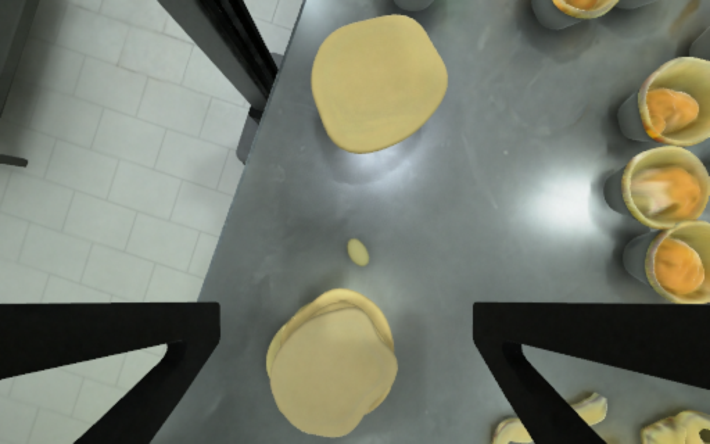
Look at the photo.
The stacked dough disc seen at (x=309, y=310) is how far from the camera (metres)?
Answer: 0.126 m, roughly.
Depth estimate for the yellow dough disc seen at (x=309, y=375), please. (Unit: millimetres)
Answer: Estimated at 118 mm.
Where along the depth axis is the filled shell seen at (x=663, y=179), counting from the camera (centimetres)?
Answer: About 13.2 cm.
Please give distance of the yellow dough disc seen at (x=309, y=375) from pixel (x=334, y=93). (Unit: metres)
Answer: approx 0.161 m
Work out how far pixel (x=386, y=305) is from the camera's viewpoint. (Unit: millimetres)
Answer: 148 mm, roughly.
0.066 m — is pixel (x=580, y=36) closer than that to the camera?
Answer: Nope
